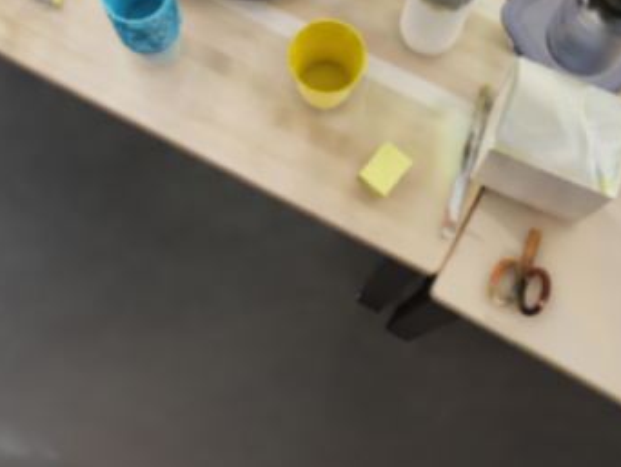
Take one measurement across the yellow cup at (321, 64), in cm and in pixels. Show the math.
True size ≈ 9.0 cm
Edge pixels: (299, 87), (355, 31)
Apparent size = sqrt((355 - 299)^2 + (87 - 31)^2) = 79 px
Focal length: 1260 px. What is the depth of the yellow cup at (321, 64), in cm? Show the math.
Depth = focal length * true size / apparent size = 1260 * 9.0 / 79 = 143.5 cm
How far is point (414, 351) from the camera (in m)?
2.394
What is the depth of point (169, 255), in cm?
247.3
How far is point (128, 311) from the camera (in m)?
2.458
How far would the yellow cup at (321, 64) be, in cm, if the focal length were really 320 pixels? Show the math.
Depth = focal length * true size / apparent size = 320 * 9.0 / 79 = 36.5 cm
